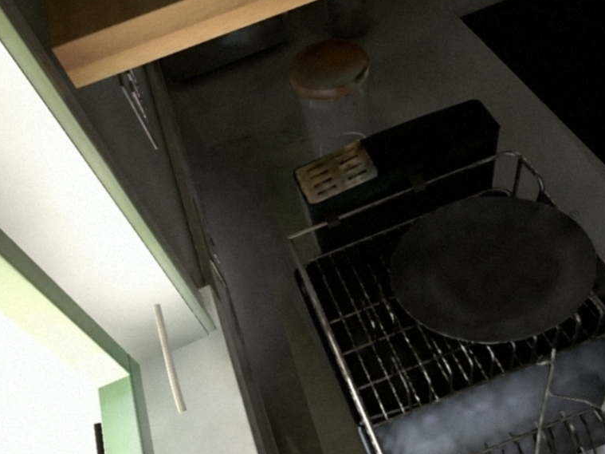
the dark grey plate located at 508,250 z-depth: 69.0 centimeters
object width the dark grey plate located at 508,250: 22.8 centimeters
